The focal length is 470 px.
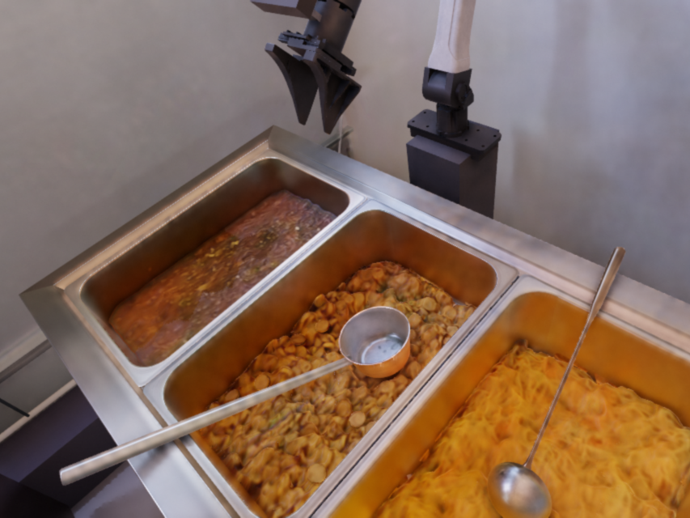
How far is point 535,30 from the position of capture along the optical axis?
3.318 feet

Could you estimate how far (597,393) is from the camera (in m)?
0.710

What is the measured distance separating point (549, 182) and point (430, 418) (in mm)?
827

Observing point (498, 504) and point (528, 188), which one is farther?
point (528, 188)

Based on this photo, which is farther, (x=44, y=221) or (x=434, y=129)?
(x=44, y=221)

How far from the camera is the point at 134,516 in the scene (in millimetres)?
1366

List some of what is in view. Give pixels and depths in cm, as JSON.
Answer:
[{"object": "steel tray", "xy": [201, 218], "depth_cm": 104.7}, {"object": "small steel ladle", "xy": [523, 490], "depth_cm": 59.0}, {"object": "large metal ladle", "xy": [383, 327], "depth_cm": 86.9}]

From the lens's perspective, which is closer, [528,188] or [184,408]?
[184,408]

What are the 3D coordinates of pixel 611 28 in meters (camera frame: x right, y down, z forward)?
(0.515, -0.444, 0.903)

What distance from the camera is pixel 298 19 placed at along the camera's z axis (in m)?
1.397

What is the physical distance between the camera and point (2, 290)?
45.45 inches

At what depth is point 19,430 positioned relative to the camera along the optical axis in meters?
1.353

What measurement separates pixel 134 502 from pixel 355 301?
1021 millimetres

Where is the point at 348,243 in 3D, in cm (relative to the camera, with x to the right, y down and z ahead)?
(0.7, -3.1, 91.6)

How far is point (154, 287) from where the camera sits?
100.9cm

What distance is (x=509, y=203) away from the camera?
4.568ft

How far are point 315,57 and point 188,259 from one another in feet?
2.016

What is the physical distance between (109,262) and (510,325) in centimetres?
76.6
